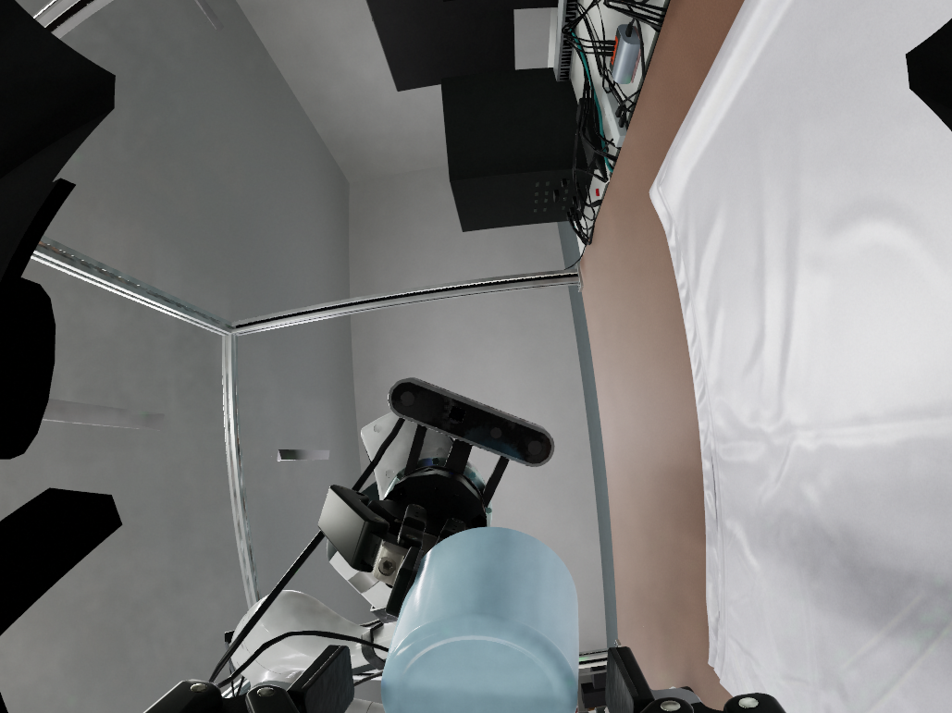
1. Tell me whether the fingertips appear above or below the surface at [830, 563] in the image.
below
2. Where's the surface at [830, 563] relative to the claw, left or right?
right
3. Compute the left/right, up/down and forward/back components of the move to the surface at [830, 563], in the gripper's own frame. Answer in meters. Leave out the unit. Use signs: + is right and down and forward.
0.272, 0.025, 0.163
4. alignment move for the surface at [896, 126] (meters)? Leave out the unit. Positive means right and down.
0.242, -0.255
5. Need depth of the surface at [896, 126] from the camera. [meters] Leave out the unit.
0.160
